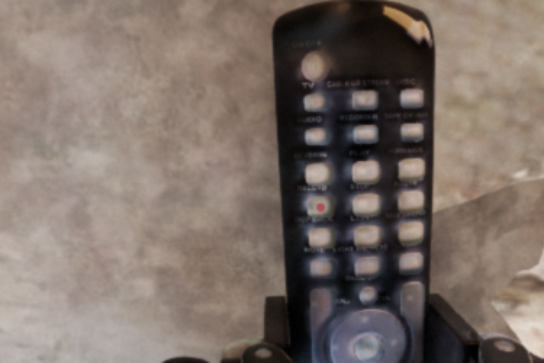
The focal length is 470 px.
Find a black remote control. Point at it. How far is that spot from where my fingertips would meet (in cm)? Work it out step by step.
Where the fingertips would meet: at (350, 318), depth ≈ 16.8 cm
Black remote control: at (367, 315), depth ≈ 14.7 cm
Forward = object depth - fingertip depth = 14.7 - 16.8 = -2.1 cm
Right of the fingertips ≈ 0.2 cm
Down from the fingertips ≈ -0.4 cm
Total distance = sqrt(forward^2 + right^2 + down^2) = sqrt((-2.1)^2 + 0.2^2 + (-0.4)^2) = 2.1 cm
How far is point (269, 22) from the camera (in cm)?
16.6
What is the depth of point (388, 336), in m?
0.149
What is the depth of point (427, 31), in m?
0.135
